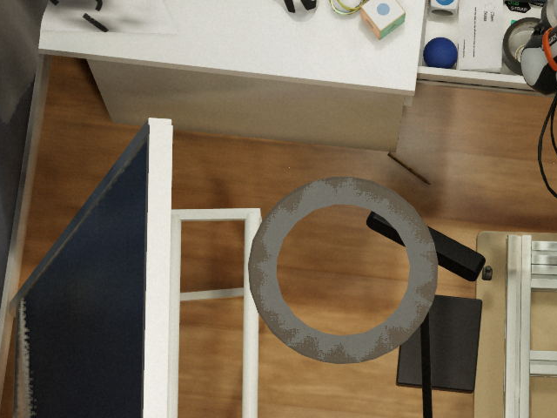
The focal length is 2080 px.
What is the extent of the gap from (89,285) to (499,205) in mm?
1379

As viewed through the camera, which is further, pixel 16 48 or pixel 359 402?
pixel 359 402

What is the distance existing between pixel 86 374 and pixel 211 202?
1.236 m

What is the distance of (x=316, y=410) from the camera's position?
13.707 feet

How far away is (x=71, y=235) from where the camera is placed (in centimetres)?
331.6

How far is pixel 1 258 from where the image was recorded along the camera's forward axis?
13.362ft

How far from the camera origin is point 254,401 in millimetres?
3162

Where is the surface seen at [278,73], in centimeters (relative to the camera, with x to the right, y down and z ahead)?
(-0.1, -23.1, 354.3)

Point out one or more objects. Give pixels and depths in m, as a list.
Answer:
- grey tape roll (530,23): 3.734 m
- multicoloured cube (384,15): 3.501 m

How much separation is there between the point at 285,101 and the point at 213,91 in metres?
0.140

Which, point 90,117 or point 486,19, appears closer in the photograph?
point 486,19

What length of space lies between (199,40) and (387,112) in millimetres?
539

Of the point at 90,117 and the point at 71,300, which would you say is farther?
the point at 90,117

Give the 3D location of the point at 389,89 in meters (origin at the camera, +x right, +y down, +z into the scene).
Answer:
(0.189, -0.204, 3.541)

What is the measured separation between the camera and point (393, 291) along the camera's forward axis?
4223 millimetres

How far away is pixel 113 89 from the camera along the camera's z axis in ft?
13.190

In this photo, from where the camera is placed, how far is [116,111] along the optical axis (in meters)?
4.202

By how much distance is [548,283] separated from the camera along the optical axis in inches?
134.75
